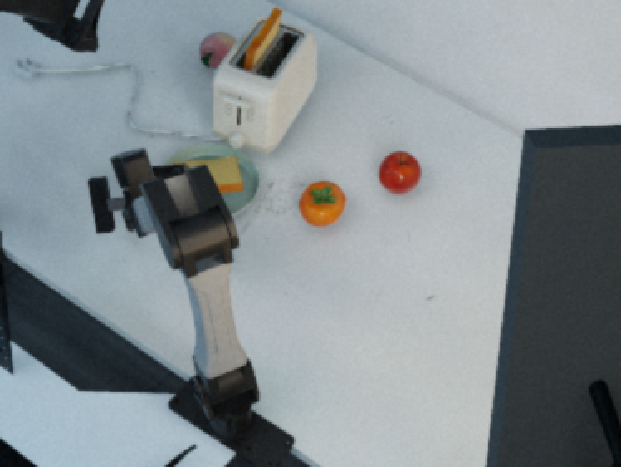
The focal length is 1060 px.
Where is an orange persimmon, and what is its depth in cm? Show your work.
Position in the image: (326, 211)
Edges: (298, 204), (344, 204)
Size in the image = 344 - 298 = 46 px
Physical size: about 8.1 cm
Distance from the camera = focal length * physical size / size in the image = 1060 * 8.1 / 46 = 186.7 cm
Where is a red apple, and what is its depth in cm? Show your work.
Position in the image: (404, 168)
Edges: (400, 151), (400, 195)
Size in the image = 195 - 151 = 44 px
Physical size: about 8.1 cm
Distance from the camera = focal length * physical size / size in the image = 1060 * 8.1 / 44 = 195.1 cm
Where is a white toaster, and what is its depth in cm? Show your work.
Position in the image: (286, 77)
Edges: (226, 139), (298, 26)
Size in the image = sqrt((298 - 226)^2 + (139 - 26)^2) = 134 px
Physical size: about 25.1 cm
Distance from the camera = focal length * physical size / size in the image = 1060 * 25.1 / 134 = 198.6 cm
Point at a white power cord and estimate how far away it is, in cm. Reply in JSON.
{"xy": [30, 68], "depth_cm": 205.5}
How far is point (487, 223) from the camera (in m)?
1.955
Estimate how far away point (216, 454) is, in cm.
160.4
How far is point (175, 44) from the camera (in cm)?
217.1
